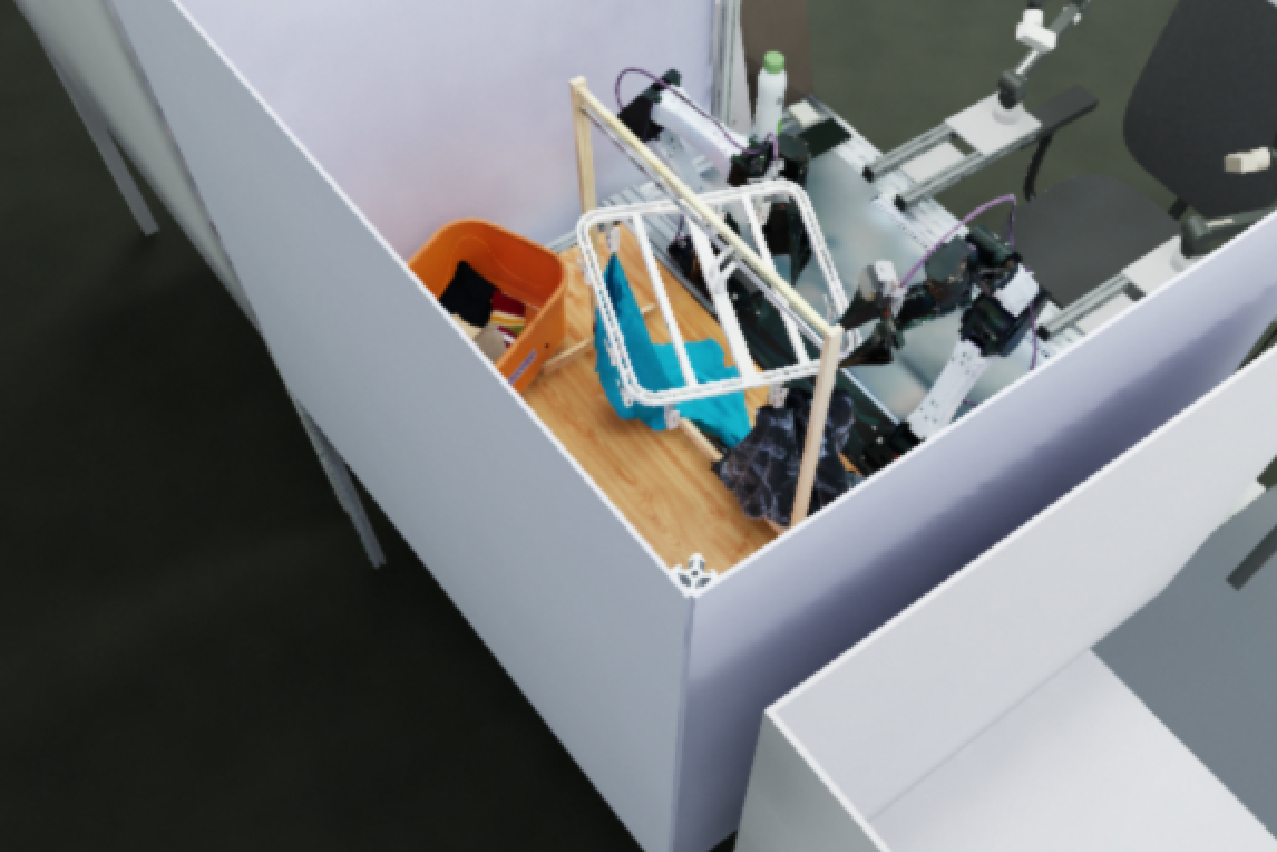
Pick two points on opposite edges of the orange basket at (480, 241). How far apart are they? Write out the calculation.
Real size ≈ 30.1 cm
Opposite edges: (450, 222), (557, 346)
Apparent size = √((557 − 450)² + (346 − 222)²) = 164 px
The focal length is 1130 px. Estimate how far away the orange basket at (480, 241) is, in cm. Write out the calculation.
Distance = focal length × real size / apparent size = 1130 × 30.1 / 164 = 207.4 cm
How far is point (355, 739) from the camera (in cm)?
262.0
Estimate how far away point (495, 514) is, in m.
1.346
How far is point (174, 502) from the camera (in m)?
2.879
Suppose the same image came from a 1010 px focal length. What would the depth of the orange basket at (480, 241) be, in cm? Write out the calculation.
Distance = focal length × real size / apparent size = 1010 × 30.1 / 164 = 185.4 cm
